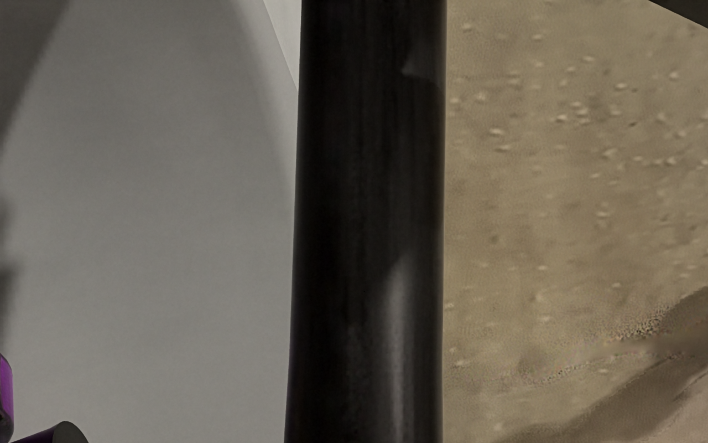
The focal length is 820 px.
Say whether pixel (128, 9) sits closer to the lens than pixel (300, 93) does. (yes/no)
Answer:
no
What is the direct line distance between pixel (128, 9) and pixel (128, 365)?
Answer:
about 20.2 centimeters
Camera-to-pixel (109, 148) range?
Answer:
about 42.7 centimeters
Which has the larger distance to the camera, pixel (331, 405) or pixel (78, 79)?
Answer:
pixel (78, 79)
